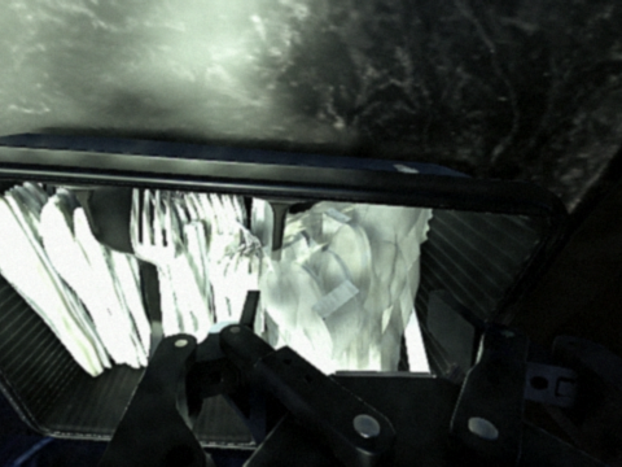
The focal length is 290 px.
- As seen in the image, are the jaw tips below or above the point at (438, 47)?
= below
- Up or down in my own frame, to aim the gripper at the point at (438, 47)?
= up
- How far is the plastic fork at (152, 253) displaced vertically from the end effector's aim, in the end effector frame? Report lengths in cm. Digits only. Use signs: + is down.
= -2.2
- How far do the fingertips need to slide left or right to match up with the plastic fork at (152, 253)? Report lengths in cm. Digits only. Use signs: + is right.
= -10.8
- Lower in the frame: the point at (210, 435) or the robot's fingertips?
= the point at (210, 435)
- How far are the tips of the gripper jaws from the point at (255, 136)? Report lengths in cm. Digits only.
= 10.8
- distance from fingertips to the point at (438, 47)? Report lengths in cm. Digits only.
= 14.3
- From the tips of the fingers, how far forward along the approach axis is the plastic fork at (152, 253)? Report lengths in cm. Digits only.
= 0.7
